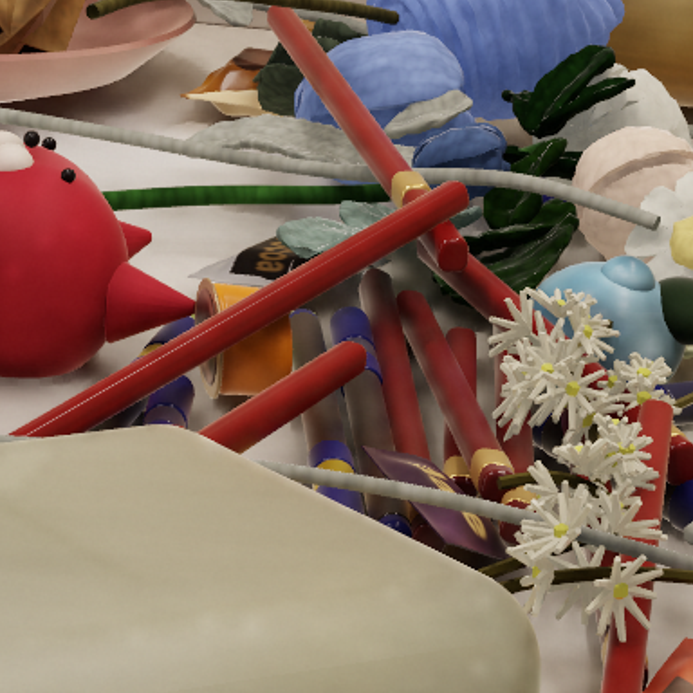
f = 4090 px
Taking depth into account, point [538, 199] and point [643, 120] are 80 millimetres apart.
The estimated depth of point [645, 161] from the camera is 997 millimetres.
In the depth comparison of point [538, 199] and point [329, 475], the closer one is point [329, 475].
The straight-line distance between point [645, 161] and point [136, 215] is 129 millimetres.
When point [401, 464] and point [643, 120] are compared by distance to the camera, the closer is point [401, 464].
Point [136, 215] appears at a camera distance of 1026 millimetres.
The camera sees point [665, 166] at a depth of 993 millimetres.
